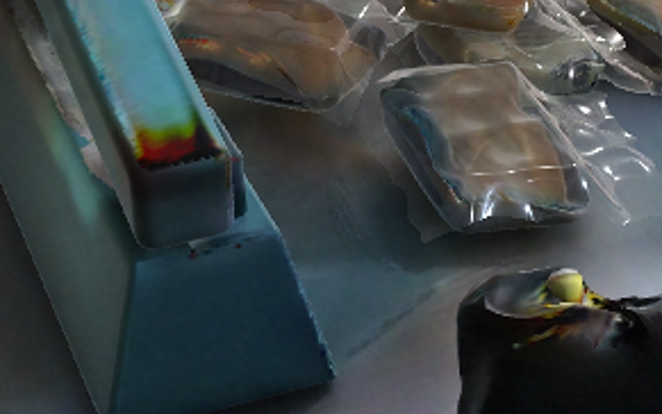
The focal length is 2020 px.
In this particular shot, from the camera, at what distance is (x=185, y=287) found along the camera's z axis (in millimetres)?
800

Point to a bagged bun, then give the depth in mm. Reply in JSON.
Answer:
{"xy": [283, 32], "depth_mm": 1018}

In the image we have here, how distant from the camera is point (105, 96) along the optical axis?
791mm

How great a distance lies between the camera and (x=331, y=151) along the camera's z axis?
101.7 cm

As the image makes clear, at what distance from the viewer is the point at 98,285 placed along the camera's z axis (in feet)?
2.73

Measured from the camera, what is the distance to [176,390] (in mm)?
823

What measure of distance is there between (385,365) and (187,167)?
0.492ft

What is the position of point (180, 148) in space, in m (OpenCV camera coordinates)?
(-0.057, -0.022, 0.765)

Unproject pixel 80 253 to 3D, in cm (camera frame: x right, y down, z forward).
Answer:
(-10.6, 2.0, 86.0)

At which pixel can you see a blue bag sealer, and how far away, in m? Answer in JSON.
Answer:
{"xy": [201, 317], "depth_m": 0.809}

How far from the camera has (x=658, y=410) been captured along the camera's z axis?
0.63 meters

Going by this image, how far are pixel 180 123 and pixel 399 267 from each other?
18.2 centimetres

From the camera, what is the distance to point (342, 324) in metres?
0.89

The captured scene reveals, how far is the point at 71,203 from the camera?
873 mm

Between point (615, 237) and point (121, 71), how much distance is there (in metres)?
0.26
